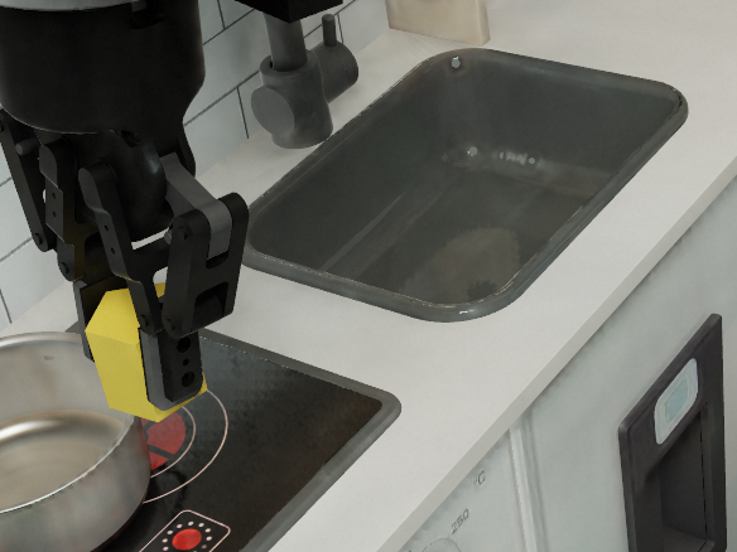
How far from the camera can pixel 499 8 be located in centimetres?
107.8

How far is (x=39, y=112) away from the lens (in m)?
0.572

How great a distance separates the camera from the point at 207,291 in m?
0.615

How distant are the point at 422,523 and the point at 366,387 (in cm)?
8.4

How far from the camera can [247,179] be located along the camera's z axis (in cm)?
95.4

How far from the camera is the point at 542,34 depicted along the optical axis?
3.410 feet

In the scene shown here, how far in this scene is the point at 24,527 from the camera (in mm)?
680

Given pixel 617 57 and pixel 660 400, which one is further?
pixel 617 57

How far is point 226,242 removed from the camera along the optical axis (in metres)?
0.584

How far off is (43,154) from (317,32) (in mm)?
425

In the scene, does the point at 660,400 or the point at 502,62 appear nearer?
the point at 660,400

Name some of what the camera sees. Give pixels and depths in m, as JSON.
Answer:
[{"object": "faucet", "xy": [322, 80], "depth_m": 0.965}, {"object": "silver metal pot", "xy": [5, 415], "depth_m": 0.784}]

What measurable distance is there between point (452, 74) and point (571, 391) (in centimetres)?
27.6

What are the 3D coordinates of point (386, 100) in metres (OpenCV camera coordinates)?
(0.011, -0.105, 0.994)

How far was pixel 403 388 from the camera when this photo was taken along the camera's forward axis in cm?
77.9

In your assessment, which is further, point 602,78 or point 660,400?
point 602,78

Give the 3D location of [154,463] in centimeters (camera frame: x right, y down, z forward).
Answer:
(-9.7, 8.5, 75.9)

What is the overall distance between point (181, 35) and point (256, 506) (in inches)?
9.34
